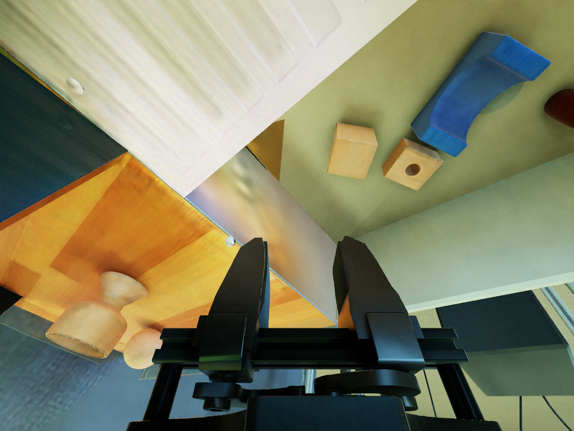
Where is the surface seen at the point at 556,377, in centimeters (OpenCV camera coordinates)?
(47.3, 28.4, 41.3)

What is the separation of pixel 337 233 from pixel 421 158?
11.5cm

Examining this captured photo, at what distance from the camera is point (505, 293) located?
0.146 m

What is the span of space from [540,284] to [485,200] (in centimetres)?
7.6

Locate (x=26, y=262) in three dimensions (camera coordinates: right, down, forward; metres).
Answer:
(-0.260, 0.047, 0.235)

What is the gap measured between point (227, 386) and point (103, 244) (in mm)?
177

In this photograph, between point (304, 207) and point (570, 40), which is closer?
point (570, 40)

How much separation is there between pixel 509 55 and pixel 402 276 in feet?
0.500

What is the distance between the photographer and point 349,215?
9.59 inches

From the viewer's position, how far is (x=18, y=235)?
20.3 centimetres

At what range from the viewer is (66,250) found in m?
0.204

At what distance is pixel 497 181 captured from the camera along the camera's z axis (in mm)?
194

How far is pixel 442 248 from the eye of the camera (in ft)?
0.615

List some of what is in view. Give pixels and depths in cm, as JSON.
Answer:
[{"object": "light wooden block", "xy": [353, 151], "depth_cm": 16.7}, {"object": "blue block", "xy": [503, 58], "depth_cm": 12.3}, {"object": "pale wooden goblet", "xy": [84, 318], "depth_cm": 18.0}, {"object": "pale wooden block", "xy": [413, 158], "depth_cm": 17.6}]

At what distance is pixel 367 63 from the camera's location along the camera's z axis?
158mm

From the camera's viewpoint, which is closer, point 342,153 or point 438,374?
point 342,153

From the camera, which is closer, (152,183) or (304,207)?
(152,183)

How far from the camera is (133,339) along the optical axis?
0.884 feet
